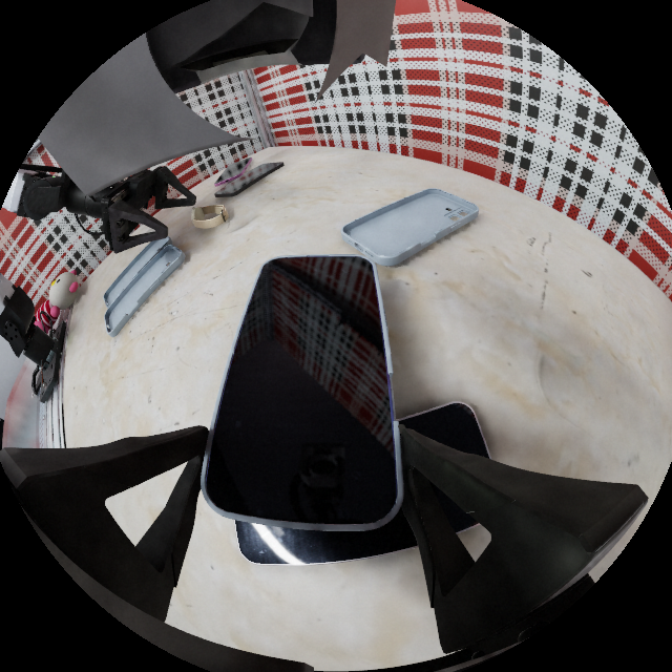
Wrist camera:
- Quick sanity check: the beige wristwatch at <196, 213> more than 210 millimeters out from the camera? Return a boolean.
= True
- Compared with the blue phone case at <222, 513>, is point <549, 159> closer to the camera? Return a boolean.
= False
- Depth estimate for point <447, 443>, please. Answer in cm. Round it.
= 11
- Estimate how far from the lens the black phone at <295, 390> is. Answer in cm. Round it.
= 10
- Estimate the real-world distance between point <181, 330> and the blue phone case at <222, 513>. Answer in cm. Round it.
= 19
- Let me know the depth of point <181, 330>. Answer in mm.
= 205
